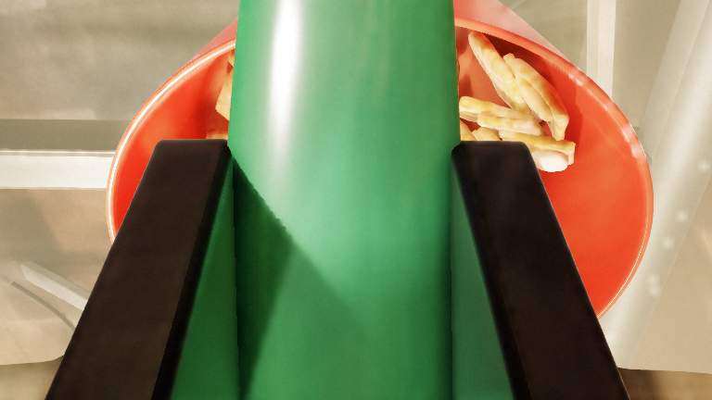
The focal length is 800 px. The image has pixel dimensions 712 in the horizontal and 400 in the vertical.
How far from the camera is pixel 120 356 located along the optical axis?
0.156ft

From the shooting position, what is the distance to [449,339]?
7.0 centimetres

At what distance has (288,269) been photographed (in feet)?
0.227

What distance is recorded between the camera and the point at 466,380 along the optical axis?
6.2cm

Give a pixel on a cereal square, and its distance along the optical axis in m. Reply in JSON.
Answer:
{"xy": [519, 90], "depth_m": 0.181}

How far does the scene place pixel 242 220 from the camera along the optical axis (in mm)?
69

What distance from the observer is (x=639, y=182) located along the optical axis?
168 millimetres

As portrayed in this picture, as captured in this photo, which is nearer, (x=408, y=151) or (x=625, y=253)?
(x=408, y=151)

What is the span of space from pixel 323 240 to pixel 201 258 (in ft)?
0.048

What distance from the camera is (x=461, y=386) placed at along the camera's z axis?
65 mm

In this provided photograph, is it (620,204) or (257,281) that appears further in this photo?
(620,204)

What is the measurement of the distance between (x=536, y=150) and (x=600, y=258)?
0.100 feet

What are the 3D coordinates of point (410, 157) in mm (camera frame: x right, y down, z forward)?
(5, -4, 68)

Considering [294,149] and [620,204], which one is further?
[620,204]

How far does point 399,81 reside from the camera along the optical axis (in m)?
0.066

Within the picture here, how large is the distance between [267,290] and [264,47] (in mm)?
21

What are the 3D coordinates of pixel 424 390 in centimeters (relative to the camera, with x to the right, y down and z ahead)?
(0.6, 1.7, 7.1)
